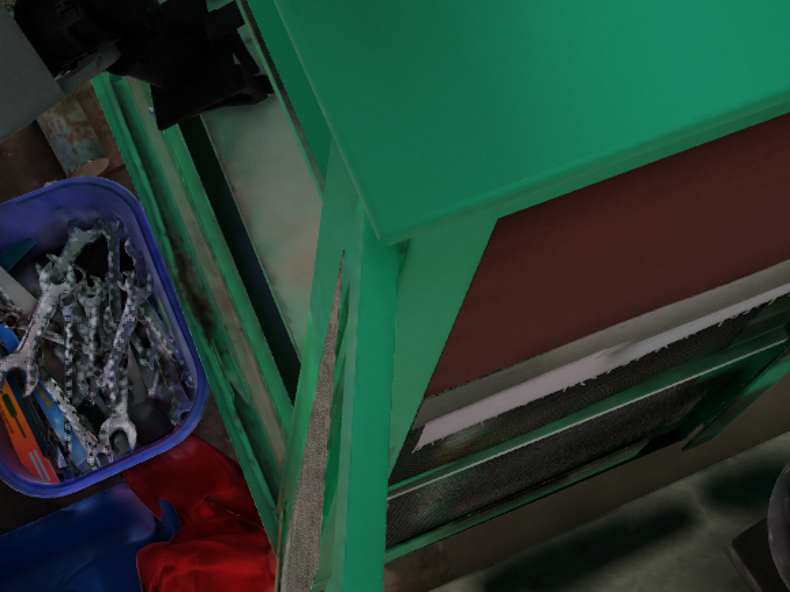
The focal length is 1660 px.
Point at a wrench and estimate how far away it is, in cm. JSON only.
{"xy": [63, 403], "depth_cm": 166.3}
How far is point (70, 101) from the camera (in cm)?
180.6
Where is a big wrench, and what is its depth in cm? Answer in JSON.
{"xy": [45, 310], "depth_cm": 168.6}
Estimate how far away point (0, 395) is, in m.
1.669
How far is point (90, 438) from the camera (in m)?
1.651
